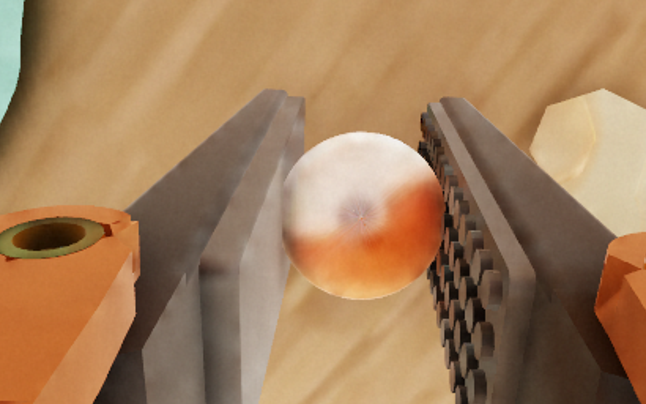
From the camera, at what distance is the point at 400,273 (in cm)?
7.7

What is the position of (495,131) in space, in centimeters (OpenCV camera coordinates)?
(2.3, -0.9, 8.3)

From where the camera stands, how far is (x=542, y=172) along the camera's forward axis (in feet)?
0.220

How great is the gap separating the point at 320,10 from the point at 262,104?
78 mm

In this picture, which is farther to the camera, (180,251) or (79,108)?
(79,108)

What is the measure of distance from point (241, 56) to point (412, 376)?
9.7 cm

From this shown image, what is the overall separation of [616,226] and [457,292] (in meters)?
0.114

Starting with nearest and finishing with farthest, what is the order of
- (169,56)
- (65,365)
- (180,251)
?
1. (65,365)
2. (180,251)
3. (169,56)

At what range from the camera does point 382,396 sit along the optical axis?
0.172 m

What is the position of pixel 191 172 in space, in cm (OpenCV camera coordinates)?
(-1.3, -0.3, 6.3)

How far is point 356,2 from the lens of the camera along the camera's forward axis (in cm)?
16.2

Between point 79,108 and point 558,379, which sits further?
point 79,108

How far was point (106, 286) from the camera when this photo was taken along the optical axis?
0.032m

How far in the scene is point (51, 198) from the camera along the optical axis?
171mm

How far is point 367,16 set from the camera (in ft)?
0.532

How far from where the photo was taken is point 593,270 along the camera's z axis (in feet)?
0.149

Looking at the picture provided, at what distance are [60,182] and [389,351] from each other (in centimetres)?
10.0

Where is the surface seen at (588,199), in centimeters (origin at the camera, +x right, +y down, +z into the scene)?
(6.9, -0.1, 16.2)

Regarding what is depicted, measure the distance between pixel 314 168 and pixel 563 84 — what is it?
4.30 inches

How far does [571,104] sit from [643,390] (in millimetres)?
141

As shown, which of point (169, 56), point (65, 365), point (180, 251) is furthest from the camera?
point (169, 56)

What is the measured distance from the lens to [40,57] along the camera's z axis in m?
0.167

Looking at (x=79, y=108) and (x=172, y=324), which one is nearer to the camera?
(x=172, y=324)
